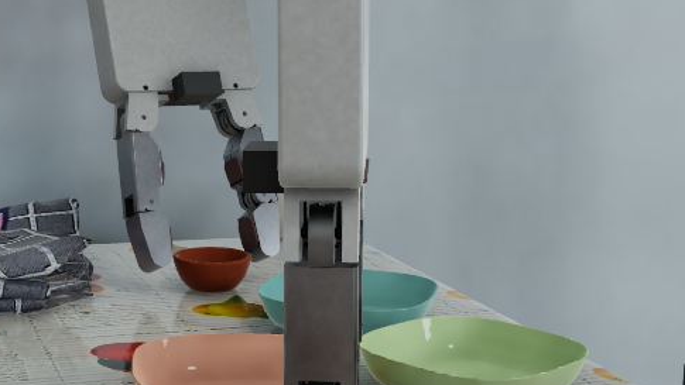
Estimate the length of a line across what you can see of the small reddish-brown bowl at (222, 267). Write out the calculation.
Actual size ≈ 6.5 cm
Edge pixels: (176, 270), (246, 270)
Size in pixels = 246 − 176 = 70 px
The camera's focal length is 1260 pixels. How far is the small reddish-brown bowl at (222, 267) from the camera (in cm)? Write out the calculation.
Distance = focal length × actual size ÷ size in pixels = 1260 × 6.5 ÷ 70 = 117.0 cm
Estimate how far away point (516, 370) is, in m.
0.941
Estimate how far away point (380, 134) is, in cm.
160.9
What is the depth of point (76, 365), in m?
0.951
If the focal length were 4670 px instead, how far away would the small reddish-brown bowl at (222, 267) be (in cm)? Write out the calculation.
Distance = focal length × actual size ÷ size in pixels = 4670 × 6.5 ÷ 70 = 433.6 cm
